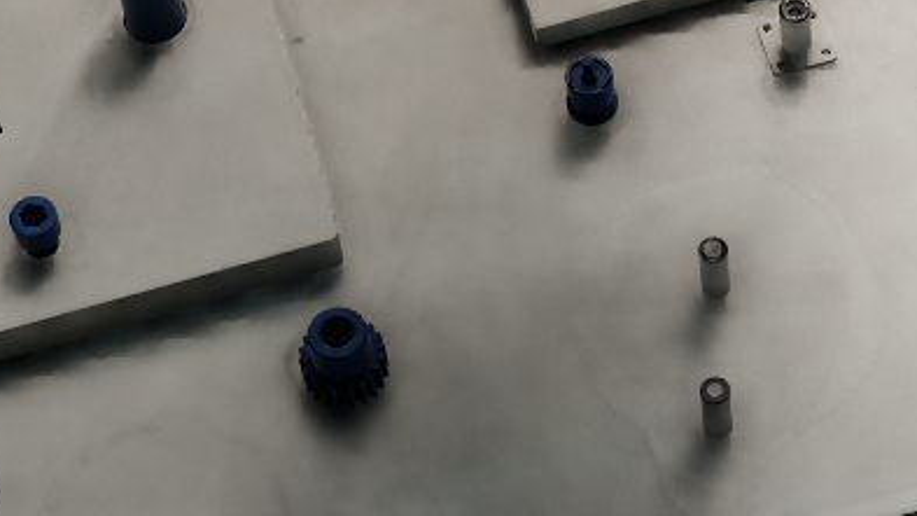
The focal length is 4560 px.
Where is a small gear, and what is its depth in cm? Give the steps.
Pixel: (355, 353)
Edge pixels: (330, 308), (354, 404)
Apparent span = sqrt((354 - 330)^2 + (404 - 308)^2) = 99 px
True span ≈ 2.6 cm
Depth = focal length * true span / apparent span = 4560 * 2.6 / 99 = 119.8 cm
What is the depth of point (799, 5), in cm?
119.7
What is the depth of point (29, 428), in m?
1.168
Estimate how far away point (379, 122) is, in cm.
120.8
